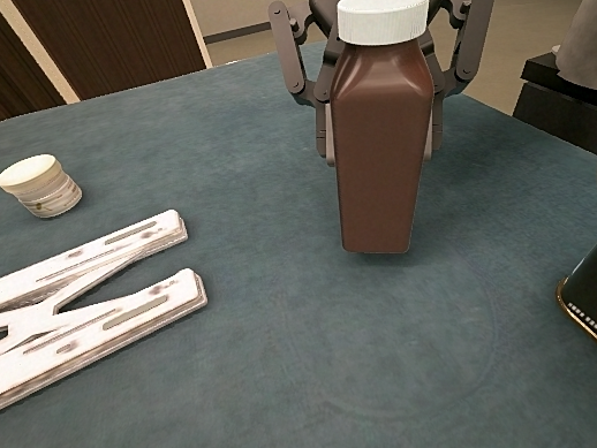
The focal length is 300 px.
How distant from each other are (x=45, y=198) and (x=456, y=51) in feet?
1.312

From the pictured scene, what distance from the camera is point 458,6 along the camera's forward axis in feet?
0.559

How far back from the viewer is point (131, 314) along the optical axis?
0.740 ft

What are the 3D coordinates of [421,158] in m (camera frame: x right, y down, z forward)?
(0.068, -0.036, 0.159)

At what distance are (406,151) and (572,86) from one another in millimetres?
381

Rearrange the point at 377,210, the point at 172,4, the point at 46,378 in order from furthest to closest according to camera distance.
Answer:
the point at 172,4, the point at 46,378, the point at 377,210

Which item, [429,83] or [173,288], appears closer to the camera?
[429,83]

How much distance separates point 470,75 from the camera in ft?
0.540

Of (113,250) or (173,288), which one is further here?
(113,250)

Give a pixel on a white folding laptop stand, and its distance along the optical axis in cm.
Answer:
(83, 346), 21.6 cm

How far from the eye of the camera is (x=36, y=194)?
0.328 m

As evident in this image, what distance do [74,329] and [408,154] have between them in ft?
0.823

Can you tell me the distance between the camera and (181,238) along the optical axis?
0.288 m

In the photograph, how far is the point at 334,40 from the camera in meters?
0.176

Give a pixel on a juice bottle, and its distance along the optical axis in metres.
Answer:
(362, 115), 0.146 metres

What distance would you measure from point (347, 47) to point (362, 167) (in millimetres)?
61

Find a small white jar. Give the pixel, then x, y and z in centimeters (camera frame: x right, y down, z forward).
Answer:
[67, 192], at (-24.8, -3.5, 34.8)

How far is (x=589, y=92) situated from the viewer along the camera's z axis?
341 millimetres

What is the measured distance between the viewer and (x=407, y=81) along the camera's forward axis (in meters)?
0.132

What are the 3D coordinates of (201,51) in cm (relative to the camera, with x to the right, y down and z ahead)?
(-37.0, -67.3, 118.5)
